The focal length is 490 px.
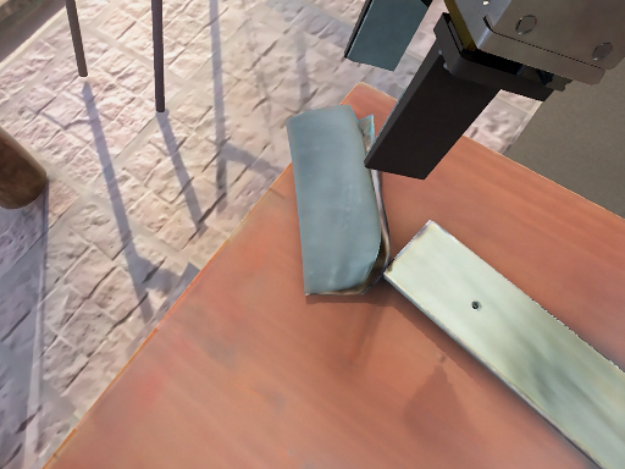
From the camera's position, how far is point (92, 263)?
3.787 feet

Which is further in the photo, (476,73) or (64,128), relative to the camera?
(64,128)

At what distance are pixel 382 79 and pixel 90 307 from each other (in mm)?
915

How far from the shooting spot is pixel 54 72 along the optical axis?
138.2 centimetres

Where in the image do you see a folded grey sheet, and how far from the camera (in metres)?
(335, 233), 0.309 metres

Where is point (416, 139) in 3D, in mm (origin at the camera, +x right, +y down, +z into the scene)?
(43, -39, 202)

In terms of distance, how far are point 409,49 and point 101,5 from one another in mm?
922

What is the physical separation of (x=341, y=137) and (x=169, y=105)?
1102mm

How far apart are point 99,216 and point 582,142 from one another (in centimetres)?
104.0

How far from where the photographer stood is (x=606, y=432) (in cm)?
26.1

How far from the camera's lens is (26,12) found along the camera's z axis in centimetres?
146.2

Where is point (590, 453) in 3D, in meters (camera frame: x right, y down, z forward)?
(0.146, 0.115, 0.258)

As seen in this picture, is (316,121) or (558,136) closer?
(316,121)

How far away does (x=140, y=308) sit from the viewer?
3.626 ft

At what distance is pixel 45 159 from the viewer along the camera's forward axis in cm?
127.3

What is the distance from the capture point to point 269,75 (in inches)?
52.30

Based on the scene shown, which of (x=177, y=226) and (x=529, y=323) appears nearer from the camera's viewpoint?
(x=529, y=323)

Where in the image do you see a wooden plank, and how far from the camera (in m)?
[527, 334], 0.282 m

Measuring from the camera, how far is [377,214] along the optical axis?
304 millimetres
